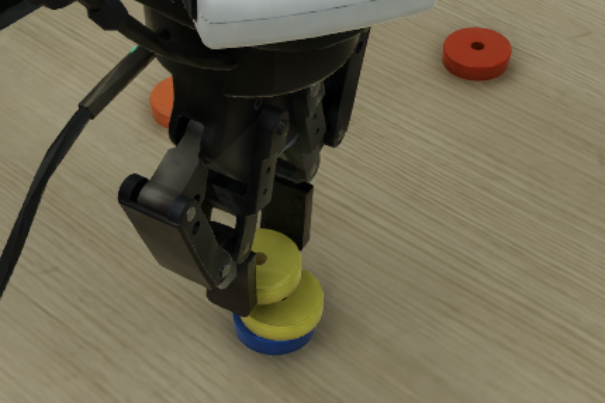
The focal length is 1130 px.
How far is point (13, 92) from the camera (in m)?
0.632
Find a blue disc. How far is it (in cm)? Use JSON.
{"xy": [277, 347], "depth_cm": 48.6}
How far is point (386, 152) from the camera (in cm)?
57.6
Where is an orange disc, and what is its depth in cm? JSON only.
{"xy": [469, 58], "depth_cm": 60.7}
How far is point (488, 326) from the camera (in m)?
0.494
